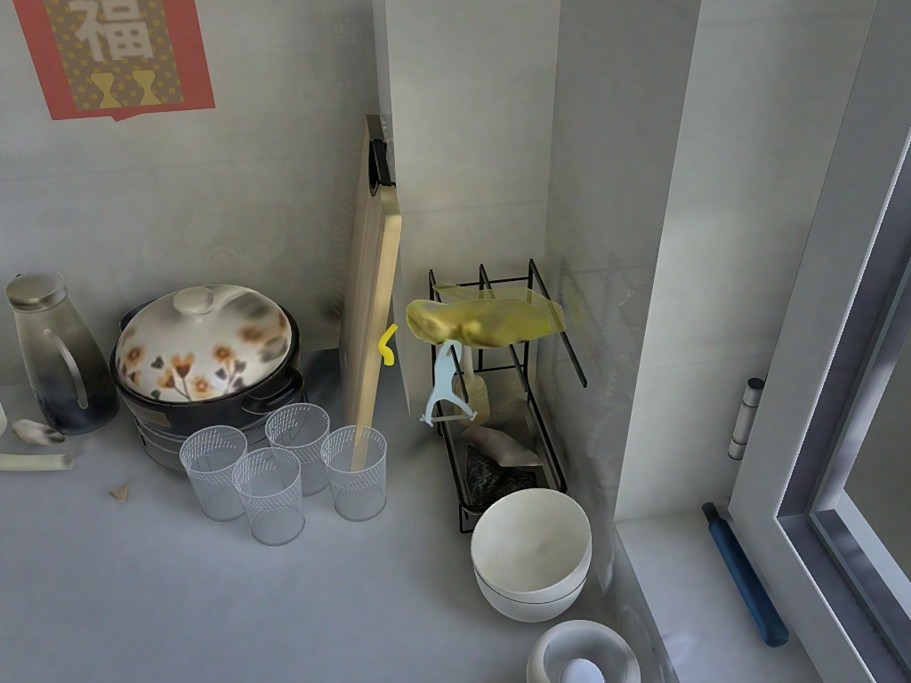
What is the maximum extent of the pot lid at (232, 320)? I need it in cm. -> About 21.8 centimeters.
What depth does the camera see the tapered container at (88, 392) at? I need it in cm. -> About 109.9 centimeters.
